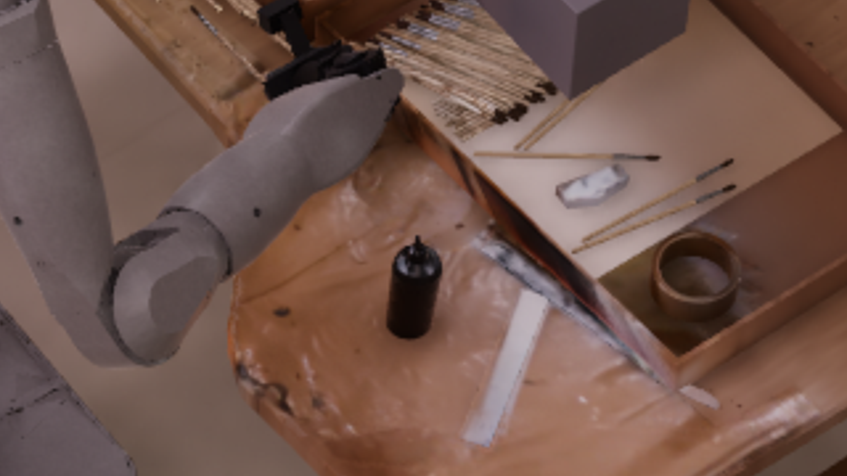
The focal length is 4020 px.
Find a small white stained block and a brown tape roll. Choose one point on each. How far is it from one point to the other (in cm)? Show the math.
Small white stained block: at (612, 181), depth: about 434.4 cm
Brown tape roll: at (694, 247), depth: about 429.4 cm
Difference across the image: about 10.9 cm
Depth difference = 434.4 - 429.4 = 5.0 cm
Straight-line distance = sqrt(difference across the image^2 + depth difference^2) = sqrt(10.9^2 + 5.0^2) = 12.0 cm
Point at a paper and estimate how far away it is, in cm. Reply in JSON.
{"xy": [723, 80], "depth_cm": 445.4}
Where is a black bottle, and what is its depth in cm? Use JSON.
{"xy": [416, 321], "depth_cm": 421.3}
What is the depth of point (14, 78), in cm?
380.1
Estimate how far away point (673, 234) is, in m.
4.33
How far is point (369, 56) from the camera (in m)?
4.21
